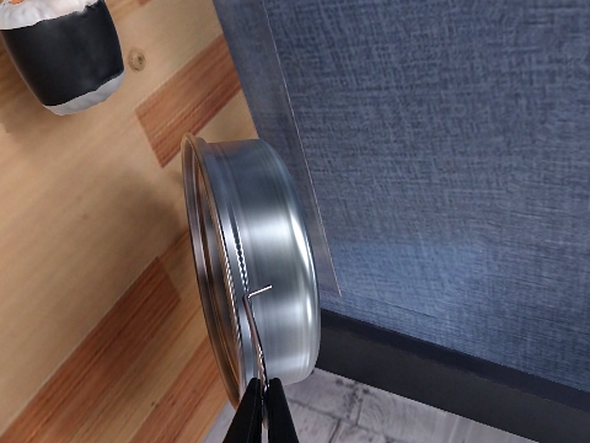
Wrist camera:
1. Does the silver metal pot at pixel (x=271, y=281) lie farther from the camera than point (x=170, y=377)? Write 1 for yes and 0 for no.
0
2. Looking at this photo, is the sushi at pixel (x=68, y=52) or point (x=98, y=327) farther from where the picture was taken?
Point (x=98, y=327) is farther.
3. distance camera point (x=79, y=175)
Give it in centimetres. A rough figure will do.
I'd say 21 centimetres.
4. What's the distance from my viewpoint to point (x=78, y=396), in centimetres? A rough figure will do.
It's about 23 centimetres away.
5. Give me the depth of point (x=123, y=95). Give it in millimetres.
Depth: 224 millimetres.
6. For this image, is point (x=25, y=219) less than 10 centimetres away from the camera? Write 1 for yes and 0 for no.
0
